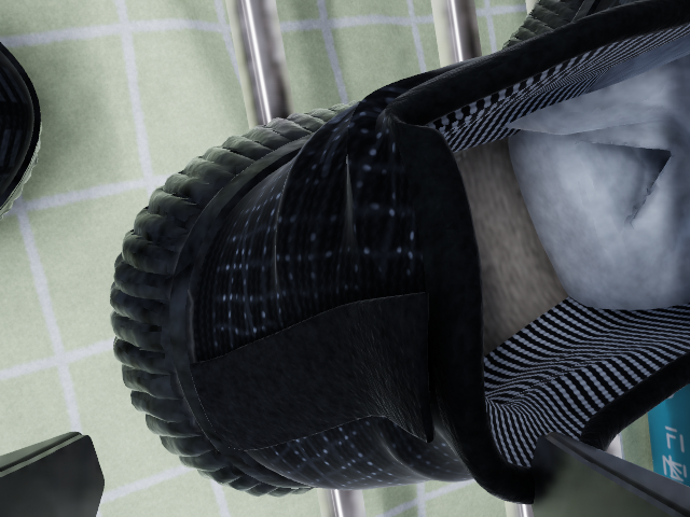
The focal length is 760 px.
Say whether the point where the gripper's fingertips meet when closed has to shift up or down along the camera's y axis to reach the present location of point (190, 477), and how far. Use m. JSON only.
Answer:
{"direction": "down", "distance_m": 0.046}

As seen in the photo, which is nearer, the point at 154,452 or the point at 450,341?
the point at 450,341

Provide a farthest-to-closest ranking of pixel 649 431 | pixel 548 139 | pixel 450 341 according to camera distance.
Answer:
pixel 649 431 > pixel 548 139 > pixel 450 341

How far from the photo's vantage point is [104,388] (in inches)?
9.40

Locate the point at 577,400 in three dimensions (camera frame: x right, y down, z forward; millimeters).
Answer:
(44, 27, 144)

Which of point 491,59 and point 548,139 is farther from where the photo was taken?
point 548,139

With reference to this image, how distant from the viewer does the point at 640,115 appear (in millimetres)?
155

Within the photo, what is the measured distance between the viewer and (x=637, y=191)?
177 mm

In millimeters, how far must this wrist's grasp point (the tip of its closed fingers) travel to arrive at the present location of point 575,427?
53

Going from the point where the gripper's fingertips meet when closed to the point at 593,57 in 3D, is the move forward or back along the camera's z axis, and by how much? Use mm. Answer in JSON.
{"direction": "forward", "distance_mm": 20}

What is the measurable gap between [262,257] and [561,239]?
87 millimetres

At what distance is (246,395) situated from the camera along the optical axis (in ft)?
0.45

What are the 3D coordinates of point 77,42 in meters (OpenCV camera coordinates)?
(-0.080, -0.065, 0.227)

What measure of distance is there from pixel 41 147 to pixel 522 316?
0.15m

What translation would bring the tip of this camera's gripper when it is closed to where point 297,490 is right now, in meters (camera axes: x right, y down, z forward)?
(-0.007, 0.025, 0.064)

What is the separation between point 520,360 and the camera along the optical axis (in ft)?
0.58

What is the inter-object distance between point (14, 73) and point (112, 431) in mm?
114

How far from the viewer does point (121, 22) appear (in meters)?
0.23

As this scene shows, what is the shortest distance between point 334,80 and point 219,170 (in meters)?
0.13

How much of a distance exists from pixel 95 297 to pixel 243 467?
0.334ft

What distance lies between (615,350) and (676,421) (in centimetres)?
20.8

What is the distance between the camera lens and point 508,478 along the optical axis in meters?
0.10

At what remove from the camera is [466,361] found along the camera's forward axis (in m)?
0.10

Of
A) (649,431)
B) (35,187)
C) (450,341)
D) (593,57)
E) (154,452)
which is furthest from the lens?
(649,431)

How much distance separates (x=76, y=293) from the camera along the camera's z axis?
0.23 metres

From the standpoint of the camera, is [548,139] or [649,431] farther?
[649,431]

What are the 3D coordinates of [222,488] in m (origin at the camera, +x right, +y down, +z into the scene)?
(-0.042, 0.079, 0.260)
